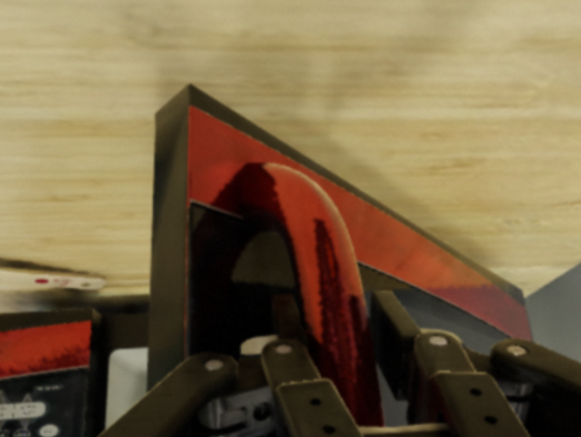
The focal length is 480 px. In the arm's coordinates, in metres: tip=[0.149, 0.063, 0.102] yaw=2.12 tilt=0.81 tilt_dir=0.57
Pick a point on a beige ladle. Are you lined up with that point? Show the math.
Beige ladle: at (46, 277)
Where the gripper would land if it went straight down: (302, 65)
Offset right in the image ≈ -0.190 m
Offset up in the image ≈ -0.201 m
Image right, in the arm's axes = (cos(yaw), sin(yaw)) = (cos(2.12), sin(2.12)) = (-0.522, 0.853)
Image up, in the arm's axes = (-sin(yaw), cos(yaw)) = (-0.853, -0.522)
Move = offset right × image right + offset up × image up = -0.190 × (-0.522, 0.853) + (-0.201) × (-0.853, -0.522) = (0.271, -0.057) m
New position = tip + move = (0.149, 0.063) + (0.271, -0.057) = (0.420, 0.006) m
Distance to move = √(0.271² + (-0.057)²) = 0.277 m
Lined up (within 0.02 m)? 0.277 ≥ 0.02, so no
